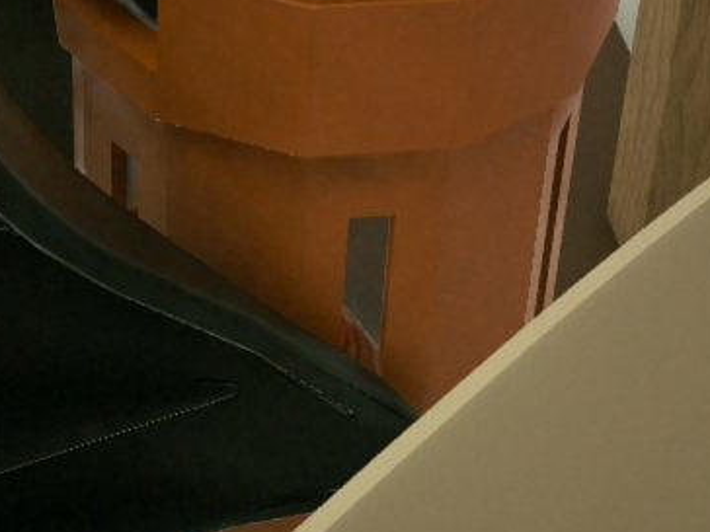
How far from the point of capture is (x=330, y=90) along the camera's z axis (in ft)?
0.905

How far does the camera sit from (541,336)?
0.132 metres

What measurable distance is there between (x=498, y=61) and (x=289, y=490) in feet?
0.224

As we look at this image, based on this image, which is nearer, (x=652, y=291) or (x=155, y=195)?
(x=652, y=291)

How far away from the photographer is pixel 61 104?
359mm

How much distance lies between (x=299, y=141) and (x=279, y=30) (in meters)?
0.015

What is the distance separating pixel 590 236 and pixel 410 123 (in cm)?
26.7

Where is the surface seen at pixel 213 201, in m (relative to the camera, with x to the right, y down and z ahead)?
(-0.018, -0.008, 0.295)

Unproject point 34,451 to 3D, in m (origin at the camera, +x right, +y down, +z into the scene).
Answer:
(-0.039, 0.023, 0.284)

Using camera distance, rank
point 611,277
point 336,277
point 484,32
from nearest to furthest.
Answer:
point 611,277 → point 484,32 → point 336,277

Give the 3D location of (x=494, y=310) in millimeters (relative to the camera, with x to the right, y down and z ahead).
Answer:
(19, 6, 315)

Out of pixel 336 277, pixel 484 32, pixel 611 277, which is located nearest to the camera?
pixel 611 277

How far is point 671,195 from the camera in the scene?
0.518 meters

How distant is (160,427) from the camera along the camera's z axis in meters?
0.299

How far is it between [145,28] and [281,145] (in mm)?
24

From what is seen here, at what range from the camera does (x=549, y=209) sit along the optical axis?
0.325 meters

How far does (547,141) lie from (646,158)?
0.217 metres

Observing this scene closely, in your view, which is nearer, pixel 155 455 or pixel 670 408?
pixel 670 408

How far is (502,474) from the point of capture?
13.4cm

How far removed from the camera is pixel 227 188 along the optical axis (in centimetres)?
29.3

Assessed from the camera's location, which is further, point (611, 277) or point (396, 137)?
point (396, 137)

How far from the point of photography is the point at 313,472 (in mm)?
311
